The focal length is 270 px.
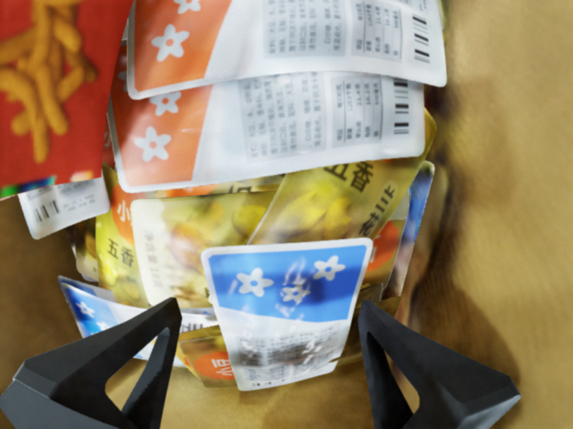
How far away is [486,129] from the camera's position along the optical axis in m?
0.069

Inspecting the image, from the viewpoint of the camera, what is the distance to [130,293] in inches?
5.18

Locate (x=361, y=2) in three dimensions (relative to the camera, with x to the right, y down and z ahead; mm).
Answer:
(26, -74, 72)

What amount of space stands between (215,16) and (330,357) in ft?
0.586

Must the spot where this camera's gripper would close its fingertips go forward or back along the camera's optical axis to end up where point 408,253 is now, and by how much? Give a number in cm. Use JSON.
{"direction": "forward", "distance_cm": 1.9}

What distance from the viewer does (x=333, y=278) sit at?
0.348ft

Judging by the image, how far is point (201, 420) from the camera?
131mm

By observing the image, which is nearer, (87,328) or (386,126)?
(386,126)

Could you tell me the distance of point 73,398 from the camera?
0.137 ft

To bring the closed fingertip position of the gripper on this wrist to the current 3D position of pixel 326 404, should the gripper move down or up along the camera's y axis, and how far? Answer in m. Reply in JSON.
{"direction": "down", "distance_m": 0.080}

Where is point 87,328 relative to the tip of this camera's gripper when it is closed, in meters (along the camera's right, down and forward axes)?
(-0.119, 0.029, 0.015)

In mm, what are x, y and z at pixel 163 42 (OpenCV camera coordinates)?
(-41, -58, 71)

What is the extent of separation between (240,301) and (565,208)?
11.3 cm

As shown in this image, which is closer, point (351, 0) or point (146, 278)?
point (351, 0)

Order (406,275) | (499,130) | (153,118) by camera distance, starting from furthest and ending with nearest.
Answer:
1. (406,275)
2. (153,118)
3. (499,130)

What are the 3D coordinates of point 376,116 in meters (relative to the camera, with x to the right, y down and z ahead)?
(0.032, -0.035, 0.090)

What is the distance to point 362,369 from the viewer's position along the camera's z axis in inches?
6.69

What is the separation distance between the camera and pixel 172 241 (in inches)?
4.11

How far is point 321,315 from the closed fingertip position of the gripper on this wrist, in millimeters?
24

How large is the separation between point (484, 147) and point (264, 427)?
183mm

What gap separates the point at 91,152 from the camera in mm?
75

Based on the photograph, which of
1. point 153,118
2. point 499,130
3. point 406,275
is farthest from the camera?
point 406,275

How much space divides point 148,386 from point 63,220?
0.093m

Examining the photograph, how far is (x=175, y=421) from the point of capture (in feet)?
0.416

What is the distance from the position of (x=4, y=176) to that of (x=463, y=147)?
0.145m

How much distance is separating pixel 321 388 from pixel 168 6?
22.0cm

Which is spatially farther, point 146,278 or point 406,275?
point 406,275
